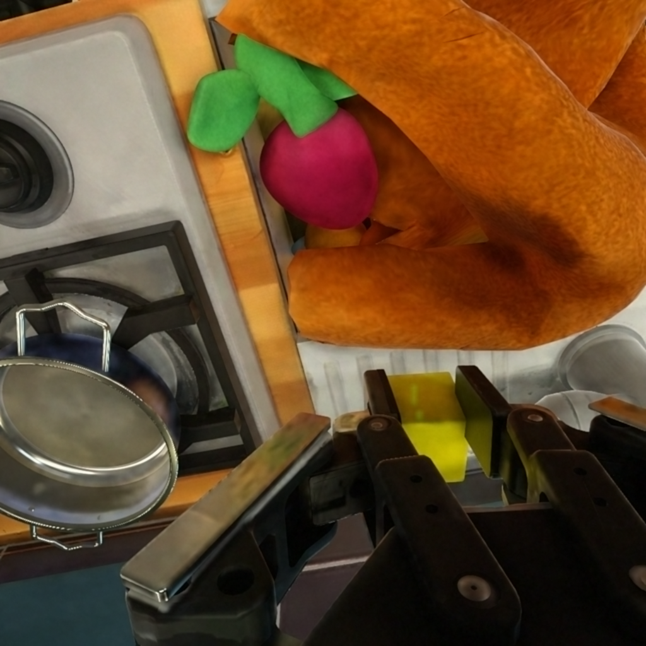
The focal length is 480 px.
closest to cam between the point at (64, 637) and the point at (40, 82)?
point at (40, 82)
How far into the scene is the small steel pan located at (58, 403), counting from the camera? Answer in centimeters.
22.5
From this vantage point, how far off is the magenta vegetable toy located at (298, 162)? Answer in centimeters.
21.3
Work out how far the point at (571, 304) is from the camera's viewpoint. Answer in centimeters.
20.3
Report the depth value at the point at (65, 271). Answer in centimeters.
21.6
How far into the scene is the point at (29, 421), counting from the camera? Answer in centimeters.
23.0
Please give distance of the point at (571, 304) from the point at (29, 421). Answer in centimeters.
25.5
